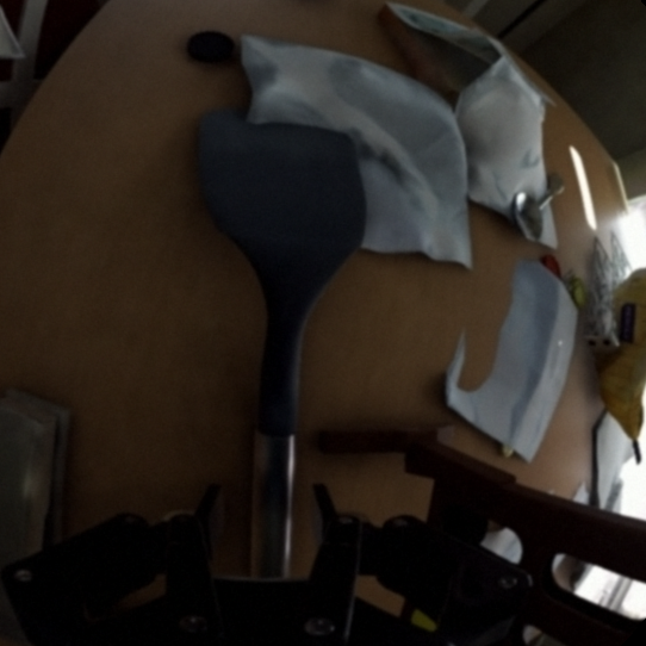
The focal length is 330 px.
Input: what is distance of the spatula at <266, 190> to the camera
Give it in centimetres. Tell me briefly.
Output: It's about 14.3 cm away.
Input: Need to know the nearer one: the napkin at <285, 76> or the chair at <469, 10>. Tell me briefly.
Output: That would be the napkin.
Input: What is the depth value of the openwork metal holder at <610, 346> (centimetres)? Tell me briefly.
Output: That's 27.0 cm.
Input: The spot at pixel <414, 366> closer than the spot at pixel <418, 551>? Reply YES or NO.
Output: NO
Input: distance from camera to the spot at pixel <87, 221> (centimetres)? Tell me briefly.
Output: 13.3 cm.
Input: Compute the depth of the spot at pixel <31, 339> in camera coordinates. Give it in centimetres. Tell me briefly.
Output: 11.8 cm, roughly.
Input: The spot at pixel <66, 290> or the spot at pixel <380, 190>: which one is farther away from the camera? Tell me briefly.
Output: That's the spot at pixel <380, 190>.
